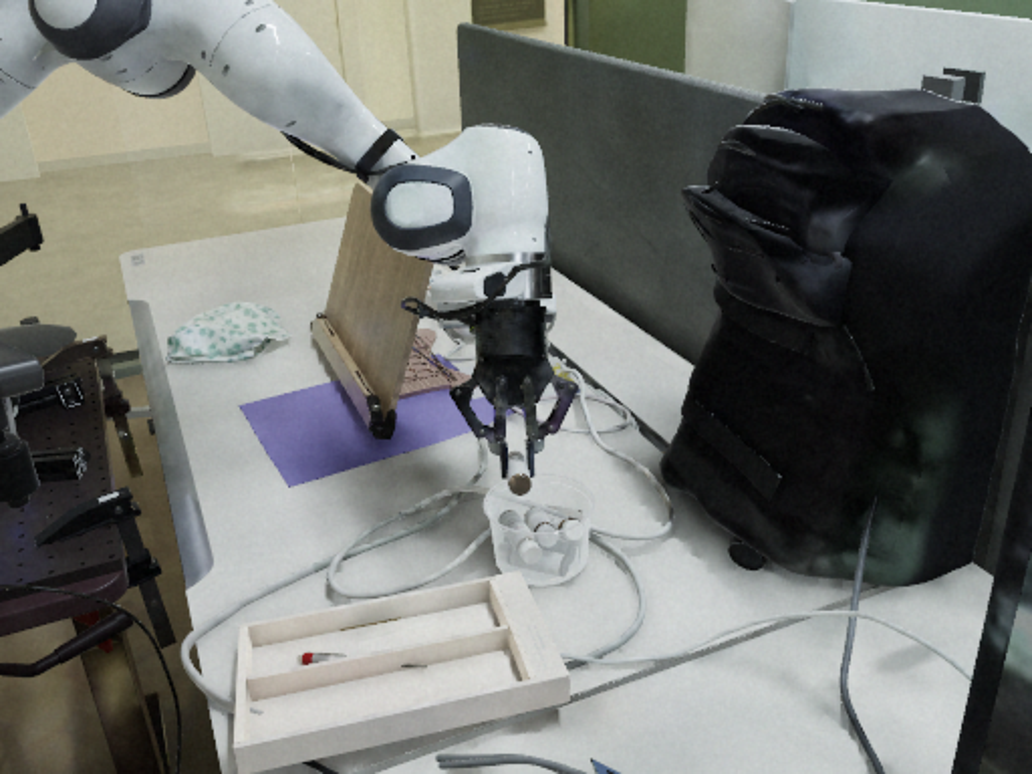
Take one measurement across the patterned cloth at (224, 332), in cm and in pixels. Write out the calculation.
True size ≈ 17.9 cm
Edges: (175, 332), (288, 332)
Size in the image = 288 − 175 = 113 px
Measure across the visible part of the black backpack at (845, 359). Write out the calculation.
True size ≈ 47.7 cm
Edges: (828, 578), (868, 91)
Size in the image = √((868 − 828)² + (578 − 91)²) = 489 px
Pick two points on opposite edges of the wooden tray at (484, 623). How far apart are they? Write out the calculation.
True size ≈ 28.0 cm
Edges: (235, 700), (552, 637)
Size in the image = √((552 − 235)² + (700 − 637)²) = 323 px
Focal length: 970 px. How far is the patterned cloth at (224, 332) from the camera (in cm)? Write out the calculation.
Distance = focal length × true size / size in the image = 970 × 17.9 / 113 = 153.7 cm
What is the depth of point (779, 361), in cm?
101.5
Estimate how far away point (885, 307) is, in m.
0.86
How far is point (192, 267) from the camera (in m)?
1.99
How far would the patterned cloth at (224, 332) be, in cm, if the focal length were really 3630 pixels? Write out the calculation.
Distance = focal length × true size / size in the image = 3630 × 17.9 / 113 = 575.0 cm
